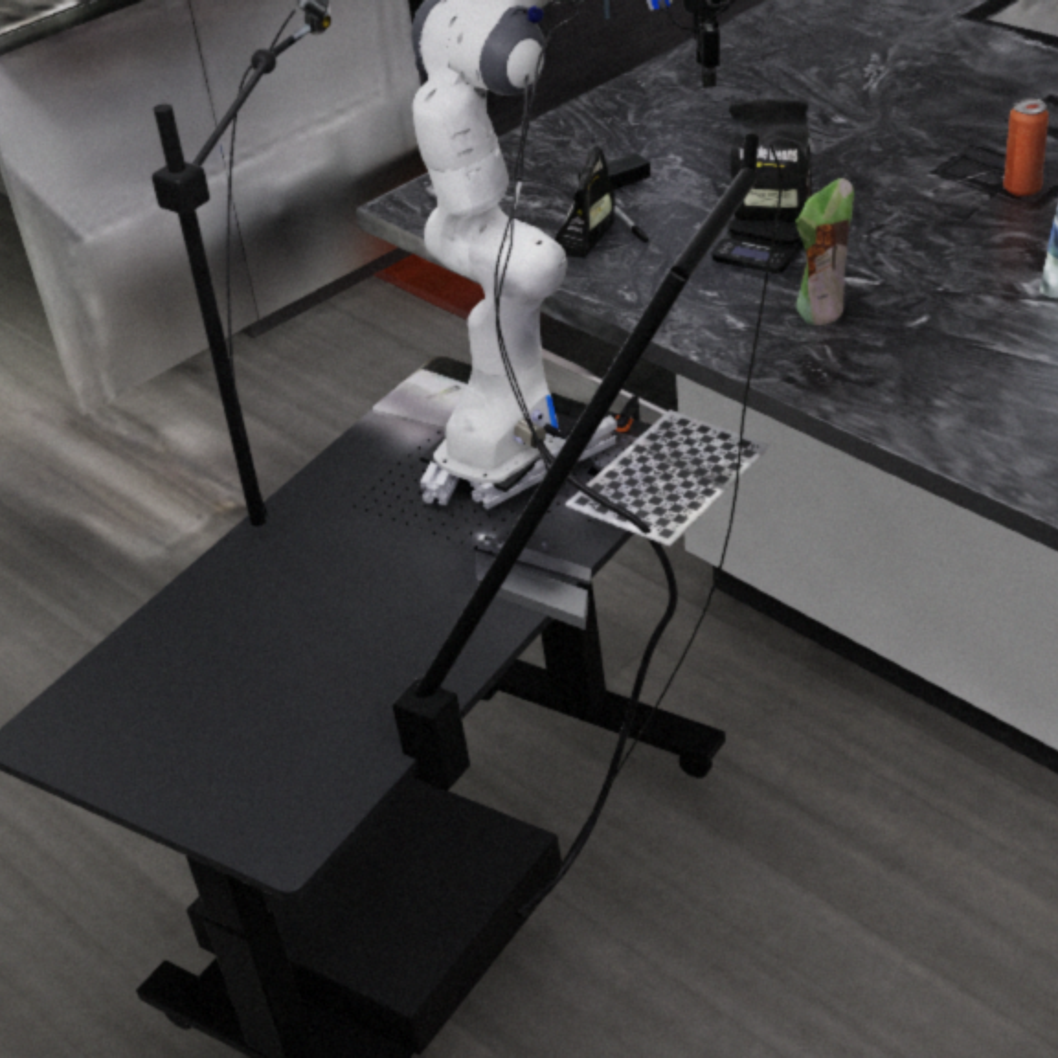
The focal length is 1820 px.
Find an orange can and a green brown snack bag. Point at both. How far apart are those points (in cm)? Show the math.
Orange can: at (1020, 140), depth ≈ 308.0 cm
Green brown snack bag: at (821, 305), depth ≈ 283.4 cm
Gap in the image plane ≈ 47.3 cm
Depth gap = 308.0 - 283.4 = 24.6 cm
Distance = sqrt(gap in the image plane^2 + depth gap^2) = sqrt(47.3^2 + 24.6^2) = 53.3 cm
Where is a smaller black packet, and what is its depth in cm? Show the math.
Position in the image: (588, 195)
Opposite edges: (574, 256), (607, 167)
Span in the image = sqrt((607 - 574)^2 + (256 - 167)^2) = 95 px
Physical span ≈ 16.7 cm
Distance from the camera = focal length * physical span / span in the image = 1820 * 16.7 / 95 = 319.9 cm
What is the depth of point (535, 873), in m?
3.014
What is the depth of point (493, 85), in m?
2.525
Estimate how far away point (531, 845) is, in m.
3.035
